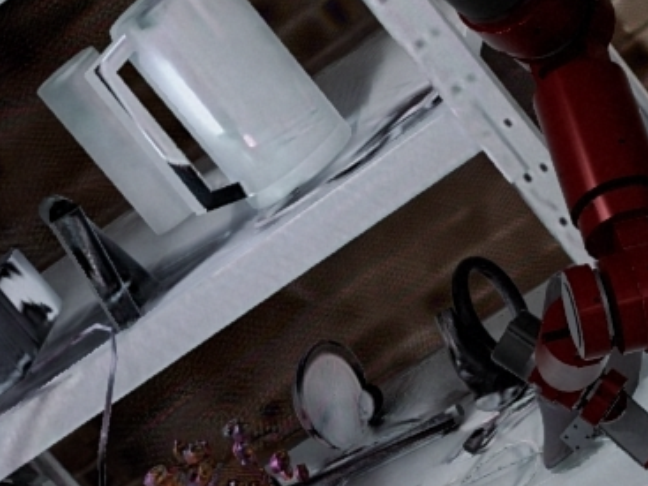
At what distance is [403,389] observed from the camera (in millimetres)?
2962

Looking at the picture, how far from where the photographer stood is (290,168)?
2.380m

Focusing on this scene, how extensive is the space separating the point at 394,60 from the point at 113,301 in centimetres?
47.7

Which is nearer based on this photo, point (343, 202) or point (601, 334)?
point (601, 334)

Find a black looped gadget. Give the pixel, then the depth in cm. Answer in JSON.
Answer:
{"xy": [474, 370], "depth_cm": 265.3}

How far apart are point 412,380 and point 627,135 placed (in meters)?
1.181

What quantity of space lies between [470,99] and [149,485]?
0.720 metres

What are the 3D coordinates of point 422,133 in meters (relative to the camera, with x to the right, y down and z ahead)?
(0.102, -0.113, 2.239)

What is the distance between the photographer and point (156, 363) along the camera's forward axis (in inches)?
93.99

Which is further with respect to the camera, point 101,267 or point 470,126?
point 101,267

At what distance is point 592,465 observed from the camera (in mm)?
2371

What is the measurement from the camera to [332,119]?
241.0cm

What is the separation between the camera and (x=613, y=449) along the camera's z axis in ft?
7.766

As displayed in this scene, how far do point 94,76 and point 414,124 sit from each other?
0.353m

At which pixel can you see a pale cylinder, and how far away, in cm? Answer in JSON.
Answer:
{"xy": [188, 66], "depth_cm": 234.5}

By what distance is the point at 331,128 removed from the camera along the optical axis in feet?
7.875

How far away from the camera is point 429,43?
7.205 ft

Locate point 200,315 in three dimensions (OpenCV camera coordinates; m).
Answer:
(-0.135, 0.079, 2.357)

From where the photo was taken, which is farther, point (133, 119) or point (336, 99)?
point (336, 99)
